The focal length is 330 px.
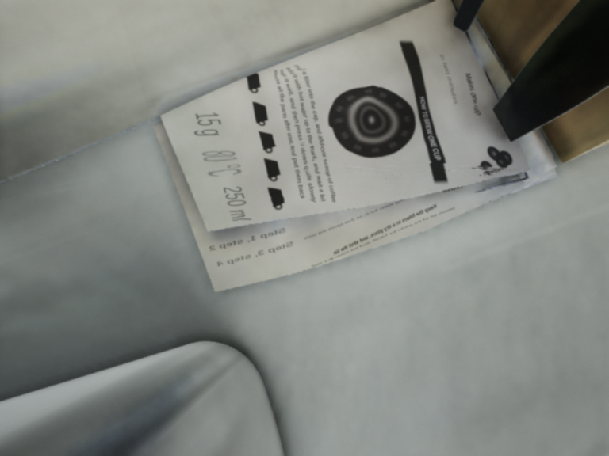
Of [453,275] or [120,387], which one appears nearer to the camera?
[120,387]

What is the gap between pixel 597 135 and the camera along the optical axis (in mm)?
163

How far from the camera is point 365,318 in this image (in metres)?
0.19

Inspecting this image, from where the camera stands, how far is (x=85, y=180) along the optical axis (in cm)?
21.6

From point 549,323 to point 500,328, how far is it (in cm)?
2.6

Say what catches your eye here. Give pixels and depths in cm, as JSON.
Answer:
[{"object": "printed papers", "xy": [345, 114], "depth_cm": 19.9}]

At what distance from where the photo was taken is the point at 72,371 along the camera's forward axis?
0.653ft

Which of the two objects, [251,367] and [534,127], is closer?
[534,127]

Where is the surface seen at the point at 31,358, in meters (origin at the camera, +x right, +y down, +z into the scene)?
(-0.167, 0.080, 0.202)

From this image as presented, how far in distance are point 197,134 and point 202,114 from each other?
0.01 meters

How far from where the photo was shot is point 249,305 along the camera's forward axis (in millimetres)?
196

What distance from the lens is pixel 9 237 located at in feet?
0.70

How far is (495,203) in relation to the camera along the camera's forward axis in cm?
19.2

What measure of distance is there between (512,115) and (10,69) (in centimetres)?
23.9

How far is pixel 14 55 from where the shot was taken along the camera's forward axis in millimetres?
143

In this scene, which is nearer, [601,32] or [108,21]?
[601,32]

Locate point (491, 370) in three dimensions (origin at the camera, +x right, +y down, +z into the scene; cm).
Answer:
(10.1, 7.8, 18.0)

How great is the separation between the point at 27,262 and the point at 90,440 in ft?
0.60
